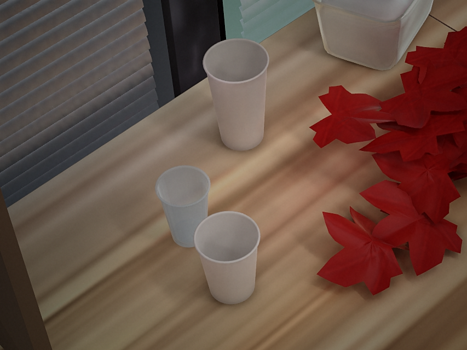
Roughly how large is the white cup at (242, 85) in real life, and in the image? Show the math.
Actual span ≈ 13.6 cm
Edges: (230, 38), (257, 145)
Span in the image = √((257 − 230)² + (145 − 38)²) = 110 px
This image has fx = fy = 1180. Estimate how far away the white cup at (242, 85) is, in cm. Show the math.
Distance from the camera = focal length × actual span ÷ span in the image = 1180 × 13.6 ÷ 110 = 145.9 cm
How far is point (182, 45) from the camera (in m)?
1.497
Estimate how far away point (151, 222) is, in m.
1.358
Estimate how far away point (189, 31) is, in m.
1.491
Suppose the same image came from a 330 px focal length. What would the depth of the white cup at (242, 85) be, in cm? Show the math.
Distance from the camera = focal length × actual span ÷ span in the image = 330 × 13.6 ÷ 110 = 40.8 cm
